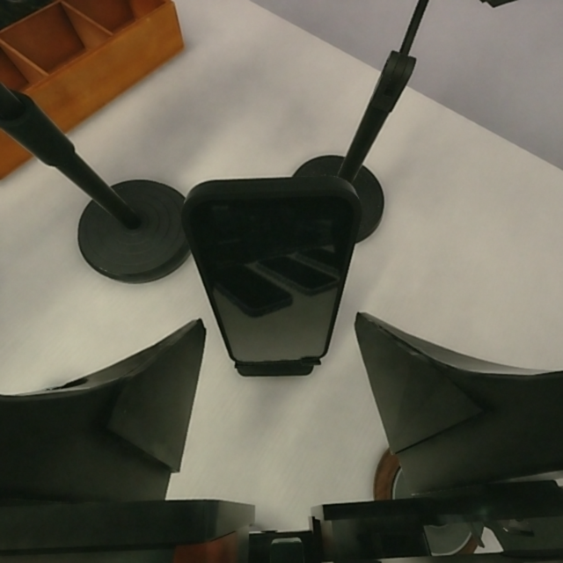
depth of the black phone stand near 367,187: 297 mm
pixel 363,143 or pixel 251,106 in front: Pixel 363,143
greater camera distance (pixel 441,551, pixel 491,16): Pixel 491,16
pixel 506,159 distance from lens: 354 mm
pixel 370,369 depth value: 130 mm
